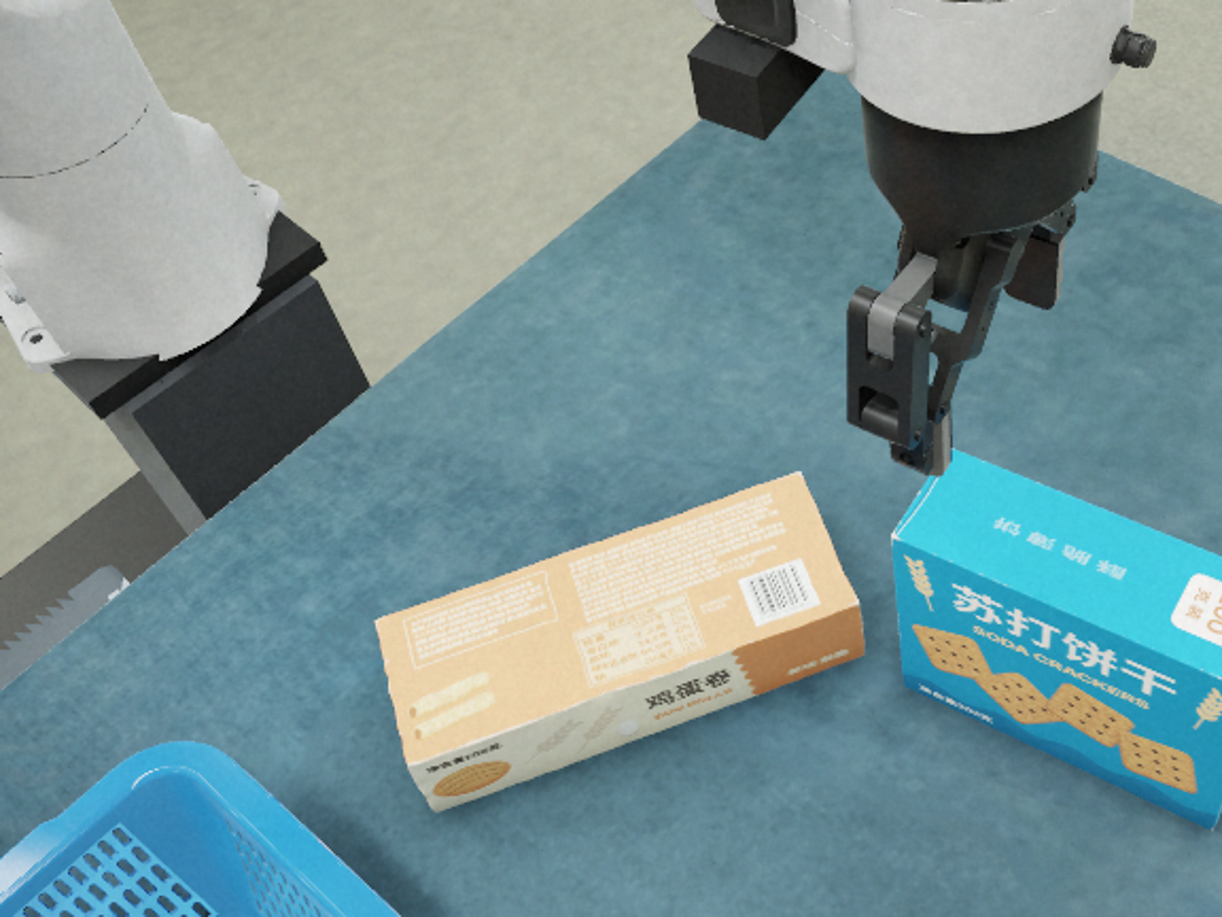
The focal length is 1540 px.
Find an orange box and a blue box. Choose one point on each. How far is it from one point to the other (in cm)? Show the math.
Orange box: at (614, 648), depth ≈ 74.4 cm
Blue box: at (1061, 576), depth ≈ 64.8 cm
Offset in the image plane ≈ 20.5 cm
Depth offset = 74.4 - 64.8 = 9.6 cm
Straight-line distance = √(offset in the image plane² + depth offset²) = √(20.5² + 9.6²) = 22.6 cm
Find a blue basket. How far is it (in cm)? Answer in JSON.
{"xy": [232, 871], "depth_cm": 70.5}
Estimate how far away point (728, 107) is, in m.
0.480
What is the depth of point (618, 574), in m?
0.769
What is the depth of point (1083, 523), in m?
0.663
